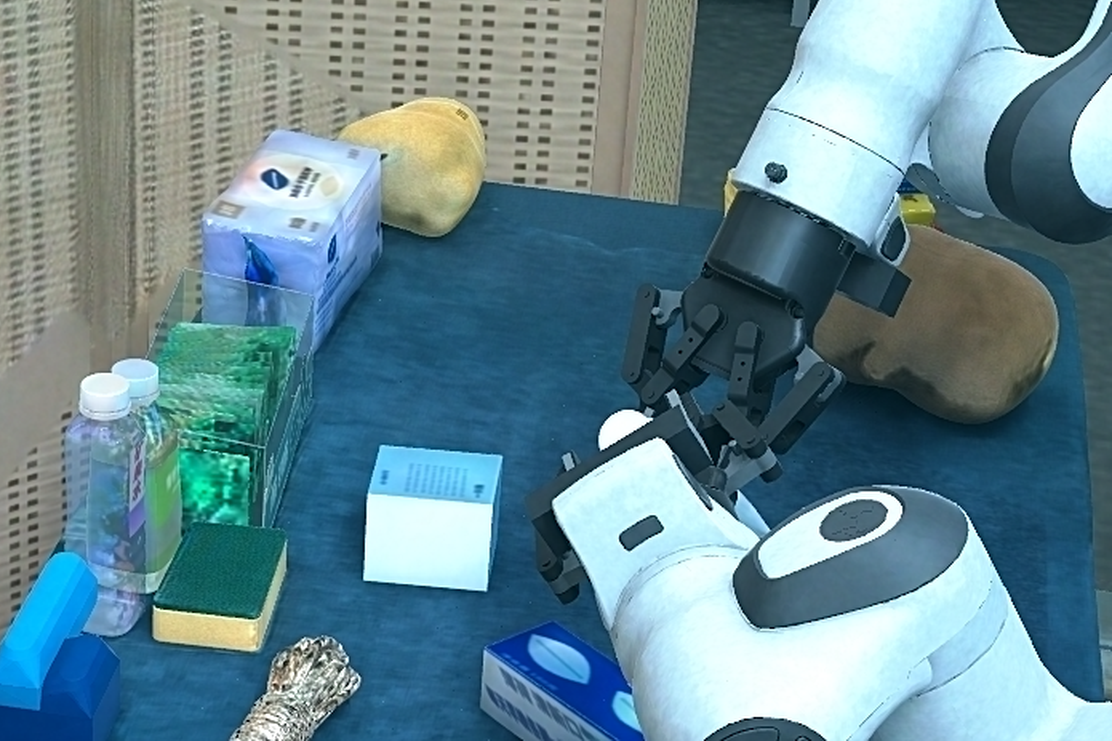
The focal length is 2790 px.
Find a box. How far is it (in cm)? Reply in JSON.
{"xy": [423, 544], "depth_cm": 187.1}
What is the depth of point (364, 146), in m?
2.362
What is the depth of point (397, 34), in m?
2.632
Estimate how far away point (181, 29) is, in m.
2.627
